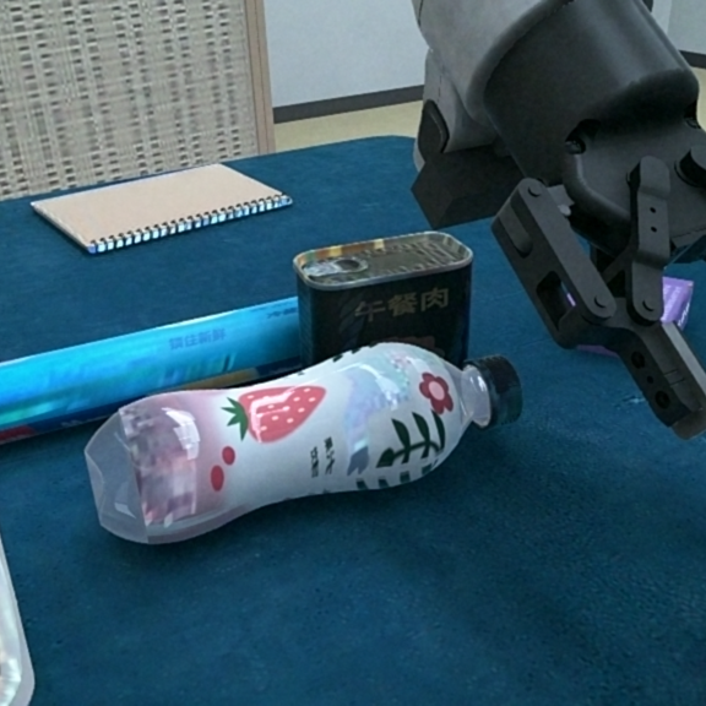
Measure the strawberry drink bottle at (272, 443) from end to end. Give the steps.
Real size ≈ 19.8 cm
Opposite edges: (92, 485), (489, 393)
Size in the image = √((489 - 92)² + (485 - 393)²) = 408 px
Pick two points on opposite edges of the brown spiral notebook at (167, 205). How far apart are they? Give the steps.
Real size ≈ 20.8 cm
Opposite edges: (58, 228), (265, 185)
Size in the image = √((265 - 58)² + (228 - 185)²) = 211 px
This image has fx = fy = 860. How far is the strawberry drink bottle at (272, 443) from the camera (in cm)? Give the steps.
Depth = focal length × real size / size in the image = 860 × 19.8 / 408 = 41.7 cm
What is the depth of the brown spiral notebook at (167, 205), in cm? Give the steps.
Depth = focal length × real size / size in the image = 860 × 20.8 / 211 = 84.8 cm
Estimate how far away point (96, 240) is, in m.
0.747
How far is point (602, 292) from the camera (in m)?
0.295
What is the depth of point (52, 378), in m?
0.475
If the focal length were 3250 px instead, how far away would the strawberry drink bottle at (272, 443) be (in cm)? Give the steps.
Depth = focal length × real size / size in the image = 3250 × 19.8 / 408 = 157.7 cm
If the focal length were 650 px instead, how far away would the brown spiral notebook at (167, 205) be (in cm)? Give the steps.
Depth = focal length × real size / size in the image = 650 × 20.8 / 211 = 64.1 cm
